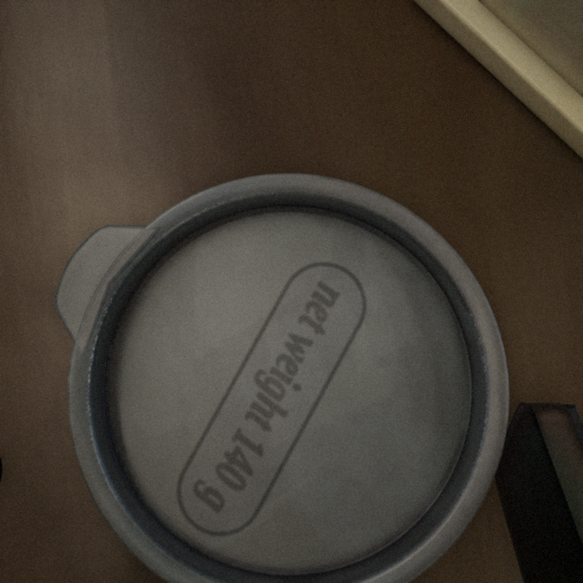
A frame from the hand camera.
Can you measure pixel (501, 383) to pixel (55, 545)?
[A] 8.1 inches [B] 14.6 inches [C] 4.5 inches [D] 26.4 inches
C
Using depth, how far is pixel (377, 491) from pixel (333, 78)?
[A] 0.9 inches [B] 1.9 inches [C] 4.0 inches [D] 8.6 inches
C
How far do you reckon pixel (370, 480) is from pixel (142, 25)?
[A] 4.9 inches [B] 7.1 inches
A
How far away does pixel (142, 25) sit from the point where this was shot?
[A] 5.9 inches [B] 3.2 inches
A
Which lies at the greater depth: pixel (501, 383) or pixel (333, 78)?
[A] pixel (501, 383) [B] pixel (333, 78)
B
